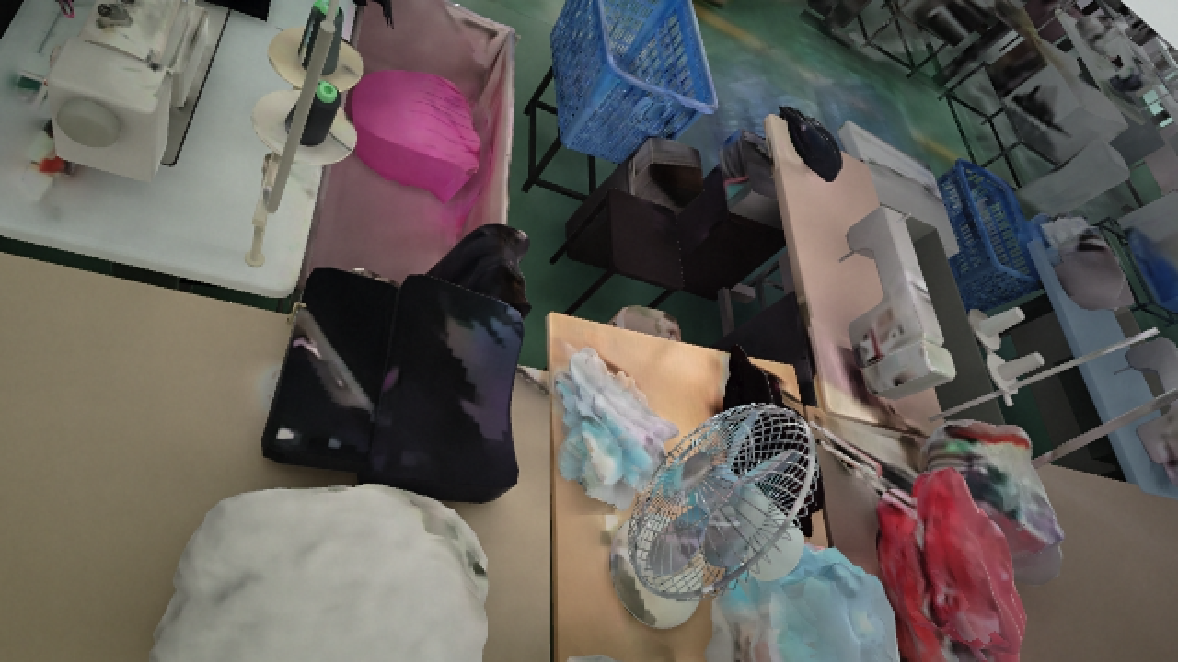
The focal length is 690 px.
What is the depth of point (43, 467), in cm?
95.3
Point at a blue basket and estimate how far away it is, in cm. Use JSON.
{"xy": [604, 85], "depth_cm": 213.3}
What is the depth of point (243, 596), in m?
0.863
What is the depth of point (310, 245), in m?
1.313
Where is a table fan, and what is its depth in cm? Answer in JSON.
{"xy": [674, 565], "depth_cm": 106.8}
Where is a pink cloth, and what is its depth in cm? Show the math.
Position in the image: (416, 122)
Endpoints: (351, 102), (480, 156)
Size in pixels = sqrt((480 - 351)^2 + (156 - 102)^2) = 140 px
Actual size ≈ 34.5 cm
Distance from the camera = focal length * actual size / size in pixels = 690 * 34.5 / 140 = 170.0 cm
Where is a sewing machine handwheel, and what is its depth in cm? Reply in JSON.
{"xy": [91, 129], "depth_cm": 96.1}
